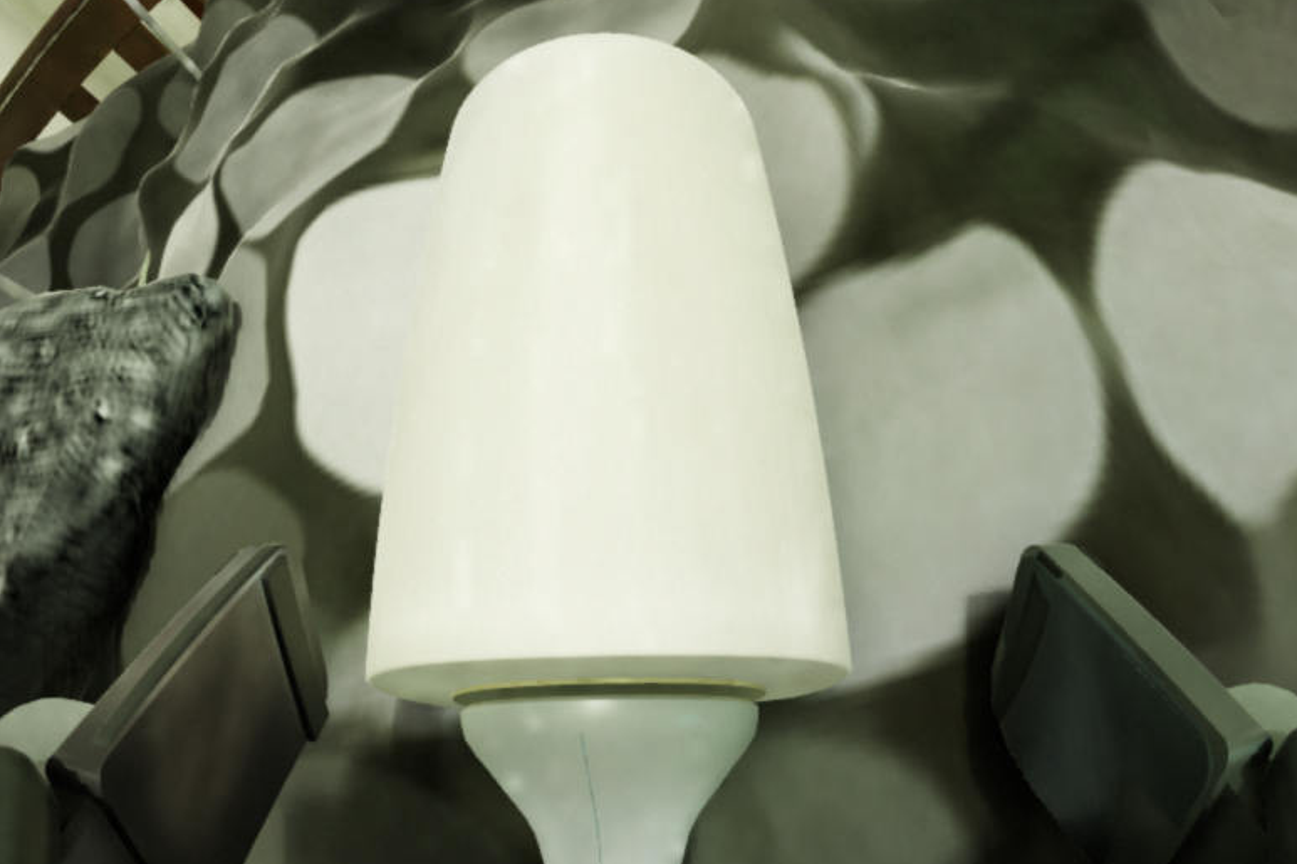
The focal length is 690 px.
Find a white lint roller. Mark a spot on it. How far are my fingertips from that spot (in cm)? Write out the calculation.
Where the fingertips would meet: at (664, 582), depth ≈ 8.3 cm
White lint roller: at (650, 470), depth ≈ 6.6 cm
Ahead = object depth - fingertip depth = 6.6 - 8.3 = -1.7 cm
Right of the fingertips ≈ -0.2 cm
Down from the fingertips ≈ -1.4 cm
Distance = sqrt(ahead^2 + right^2 + down^2) = sqrt((-1.7)^2 + (-0.2)^2 + (-1.4)^2) = 2.2 cm
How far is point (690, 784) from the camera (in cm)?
7.1
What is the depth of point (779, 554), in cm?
6.8
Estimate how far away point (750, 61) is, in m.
0.144
